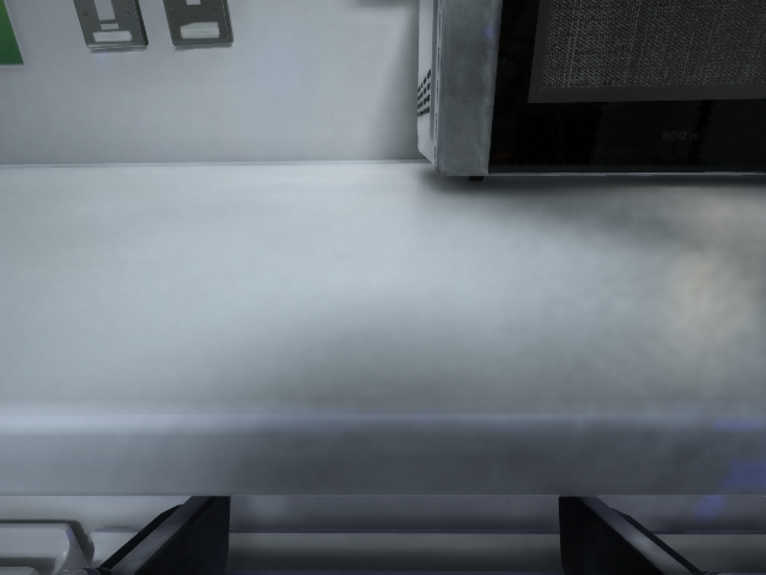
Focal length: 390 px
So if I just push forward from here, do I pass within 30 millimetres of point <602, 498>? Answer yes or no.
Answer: No
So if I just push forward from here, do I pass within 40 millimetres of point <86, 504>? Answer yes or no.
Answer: No
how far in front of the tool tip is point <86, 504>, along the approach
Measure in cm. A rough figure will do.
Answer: 1 centimetre
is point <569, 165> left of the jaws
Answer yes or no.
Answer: No
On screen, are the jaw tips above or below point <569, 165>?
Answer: Below
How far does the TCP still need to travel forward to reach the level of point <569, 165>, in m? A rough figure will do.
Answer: 0.18 metres
